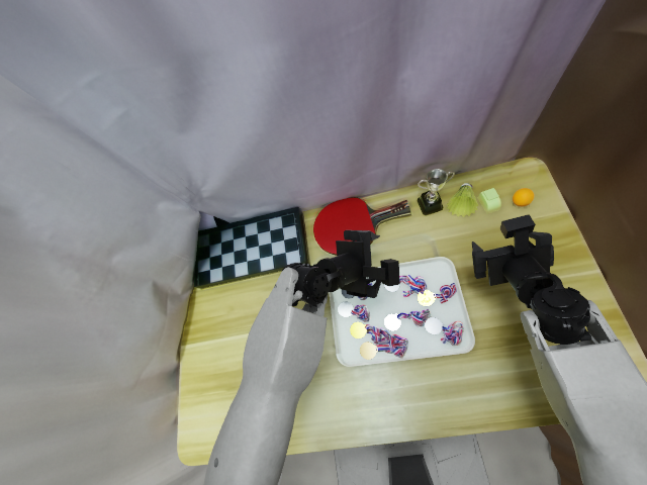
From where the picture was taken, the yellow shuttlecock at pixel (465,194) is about 28.1 inches away.
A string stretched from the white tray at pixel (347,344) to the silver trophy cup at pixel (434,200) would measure 16.7 inches.
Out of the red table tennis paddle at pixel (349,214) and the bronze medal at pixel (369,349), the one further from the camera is the red table tennis paddle.
